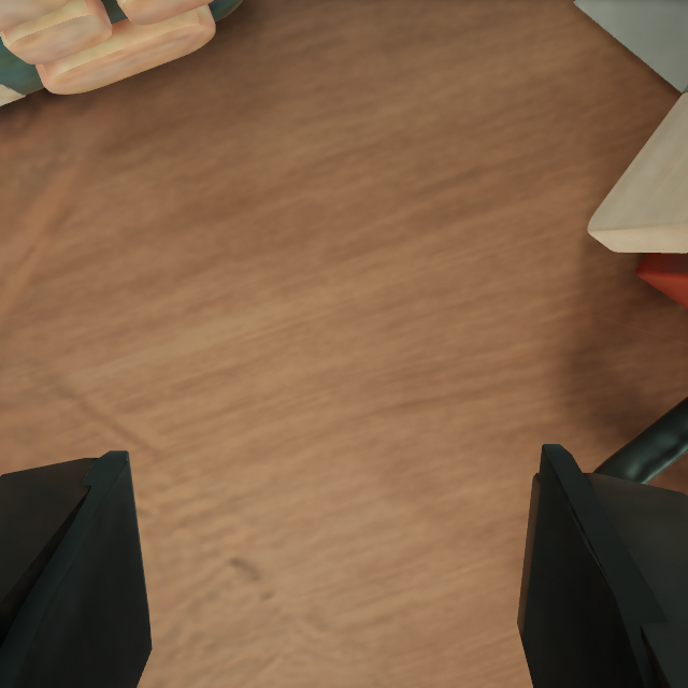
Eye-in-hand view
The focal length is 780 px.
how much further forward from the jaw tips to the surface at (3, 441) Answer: 10.0 cm
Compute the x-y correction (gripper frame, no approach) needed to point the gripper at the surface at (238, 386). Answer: left: 2.5 cm, down: 3.7 cm
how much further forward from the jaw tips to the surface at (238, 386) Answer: 10.5 cm
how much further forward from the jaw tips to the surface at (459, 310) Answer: 11.1 cm
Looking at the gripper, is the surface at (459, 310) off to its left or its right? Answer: right
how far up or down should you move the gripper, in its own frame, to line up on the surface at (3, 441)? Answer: down: 4.9 cm
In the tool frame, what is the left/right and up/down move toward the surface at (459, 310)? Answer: right: 2.9 cm, down: 2.0 cm
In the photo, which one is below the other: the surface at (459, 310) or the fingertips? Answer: the fingertips
